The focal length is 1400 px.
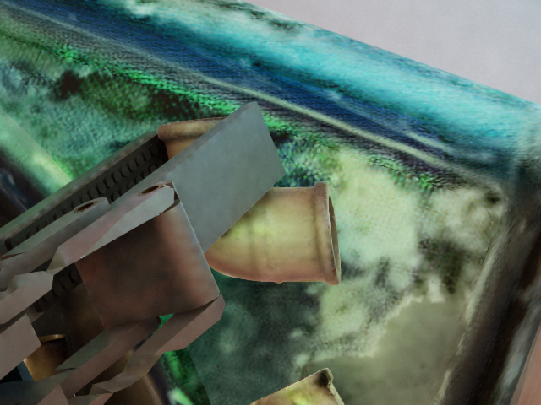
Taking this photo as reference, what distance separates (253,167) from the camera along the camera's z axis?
36.8 cm

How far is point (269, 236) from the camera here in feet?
1.232

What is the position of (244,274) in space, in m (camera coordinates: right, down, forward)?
(-0.007, 0.020, 0.383)

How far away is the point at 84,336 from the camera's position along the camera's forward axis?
1.734 feet

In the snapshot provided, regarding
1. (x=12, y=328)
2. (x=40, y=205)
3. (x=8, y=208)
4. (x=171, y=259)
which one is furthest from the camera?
(x=8, y=208)

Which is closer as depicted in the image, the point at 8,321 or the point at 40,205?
the point at 8,321

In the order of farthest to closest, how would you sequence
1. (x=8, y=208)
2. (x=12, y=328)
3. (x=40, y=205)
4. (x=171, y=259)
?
(x=8, y=208)
(x=40, y=205)
(x=171, y=259)
(x=12, y=328)

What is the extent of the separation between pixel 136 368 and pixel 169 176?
0.203 feet

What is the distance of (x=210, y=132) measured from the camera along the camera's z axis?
14.12 inches

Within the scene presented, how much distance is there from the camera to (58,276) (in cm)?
34.7

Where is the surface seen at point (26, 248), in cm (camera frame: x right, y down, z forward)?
(-5.1, 1.0, 29.1)

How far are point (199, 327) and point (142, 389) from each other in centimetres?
18.6

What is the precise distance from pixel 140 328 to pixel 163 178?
4.0cm

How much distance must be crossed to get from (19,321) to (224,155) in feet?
0.359

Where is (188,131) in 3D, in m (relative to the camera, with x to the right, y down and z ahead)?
(-0.022, -0.019, 0.377)

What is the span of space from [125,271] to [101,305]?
1.2 cm

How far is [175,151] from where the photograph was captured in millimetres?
382

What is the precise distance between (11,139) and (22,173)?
0.011 meters

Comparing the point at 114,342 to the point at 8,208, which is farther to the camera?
the point at 8,208

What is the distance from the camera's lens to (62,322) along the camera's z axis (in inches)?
21.03

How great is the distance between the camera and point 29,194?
0.428 m

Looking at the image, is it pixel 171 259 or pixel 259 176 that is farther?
pixel 259 176

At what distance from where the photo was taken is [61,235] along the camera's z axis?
295mm
